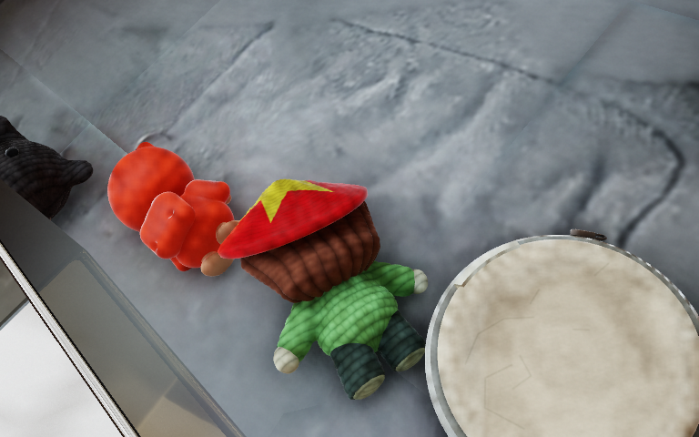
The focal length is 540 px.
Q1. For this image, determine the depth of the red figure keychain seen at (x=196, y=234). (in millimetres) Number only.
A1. 271

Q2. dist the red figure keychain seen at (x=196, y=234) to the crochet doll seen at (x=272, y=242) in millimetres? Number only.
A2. 66

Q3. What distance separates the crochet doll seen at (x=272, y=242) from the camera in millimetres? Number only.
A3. 222

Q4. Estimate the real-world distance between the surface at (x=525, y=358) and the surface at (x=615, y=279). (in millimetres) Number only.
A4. 44

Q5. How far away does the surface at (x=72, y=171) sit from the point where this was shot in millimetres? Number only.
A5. 324

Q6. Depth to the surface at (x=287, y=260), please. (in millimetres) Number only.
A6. 226

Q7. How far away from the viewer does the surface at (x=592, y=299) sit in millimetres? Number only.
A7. 196

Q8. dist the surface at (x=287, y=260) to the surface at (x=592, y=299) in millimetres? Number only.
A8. 119

